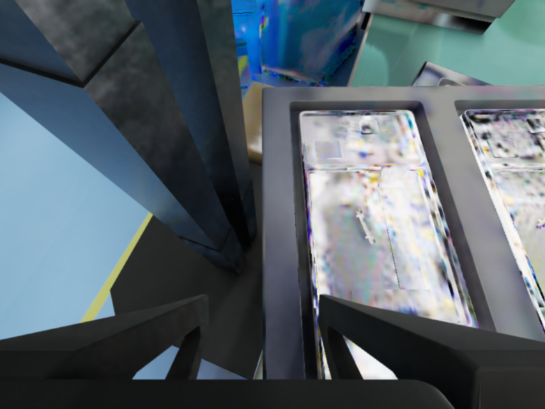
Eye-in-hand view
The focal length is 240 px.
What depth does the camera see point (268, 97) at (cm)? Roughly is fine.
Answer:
Around 16 centimeters
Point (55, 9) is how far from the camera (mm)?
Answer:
Around 80 millimeters
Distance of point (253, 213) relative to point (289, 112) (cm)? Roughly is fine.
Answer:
Around 44 centimeters
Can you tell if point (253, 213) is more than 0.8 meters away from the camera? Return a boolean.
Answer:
False
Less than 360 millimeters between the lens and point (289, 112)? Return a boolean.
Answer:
True
